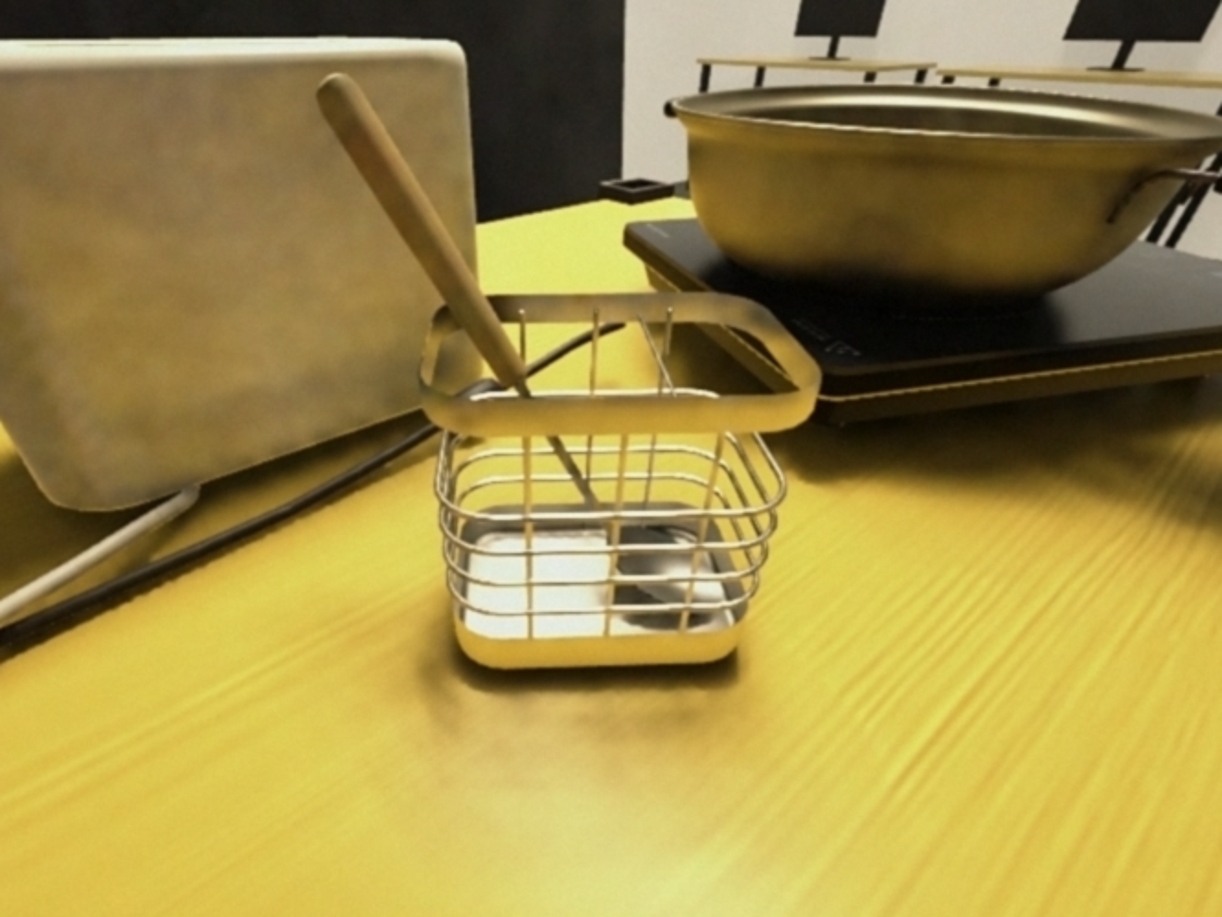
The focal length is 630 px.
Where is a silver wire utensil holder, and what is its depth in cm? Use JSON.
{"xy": [528, 585], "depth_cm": 17.8}
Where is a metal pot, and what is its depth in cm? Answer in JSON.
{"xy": [1072, 160], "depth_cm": 24.6}
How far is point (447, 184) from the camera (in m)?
0.279
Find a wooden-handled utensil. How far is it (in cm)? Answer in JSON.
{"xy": [375, 164], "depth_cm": 17.0}
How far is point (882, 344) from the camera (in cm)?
29.1
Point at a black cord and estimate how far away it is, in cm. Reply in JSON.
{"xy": [105, 594], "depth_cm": 22.5}
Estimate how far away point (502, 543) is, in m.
0.250
